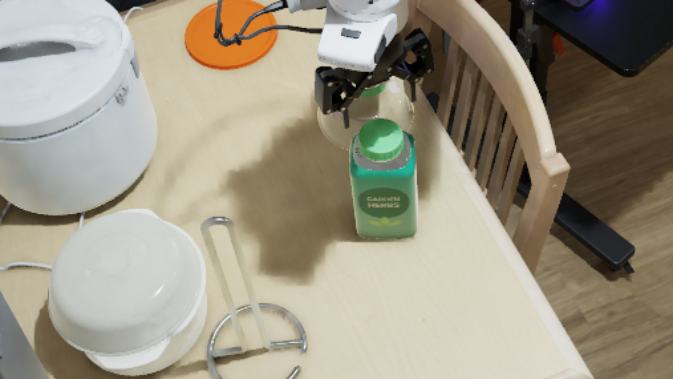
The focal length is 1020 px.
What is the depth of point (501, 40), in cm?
153.1
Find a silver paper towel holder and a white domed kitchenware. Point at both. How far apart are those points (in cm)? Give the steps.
Silver paper towel holder: pixel (259, 322), depth: about 129.8 cm
White domed kitchenware: pixel (114, 310), depth: about 125.8 cm
Offset across the image: about 17.7 cm
Depth offset = 129.8 - 125.8 = 4.0 cm
Total distance = sqrt(offset across the image^2 + depth offset^2) = sqrt(17.7^2 + 4.0^2) = 18.1 cm
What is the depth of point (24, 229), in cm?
151.7
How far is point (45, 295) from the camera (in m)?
1.441
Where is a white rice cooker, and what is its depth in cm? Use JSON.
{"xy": [48, 80], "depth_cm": 138.7}
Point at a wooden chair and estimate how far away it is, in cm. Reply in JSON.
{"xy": [506, 81], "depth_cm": 153.0}
